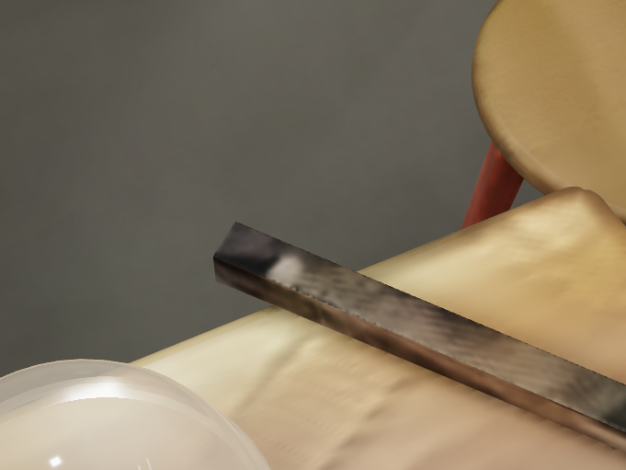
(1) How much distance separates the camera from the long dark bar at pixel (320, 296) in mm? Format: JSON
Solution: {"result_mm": 337}
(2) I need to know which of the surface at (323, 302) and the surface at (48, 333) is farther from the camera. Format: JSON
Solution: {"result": "surface at (48, 333)"}
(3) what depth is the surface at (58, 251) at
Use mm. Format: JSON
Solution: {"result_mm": 1591}
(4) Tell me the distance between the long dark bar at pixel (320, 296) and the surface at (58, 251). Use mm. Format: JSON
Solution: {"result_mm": 1310}
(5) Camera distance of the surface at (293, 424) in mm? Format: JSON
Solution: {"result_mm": 326}
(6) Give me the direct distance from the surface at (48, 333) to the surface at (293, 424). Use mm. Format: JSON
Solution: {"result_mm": 1240}
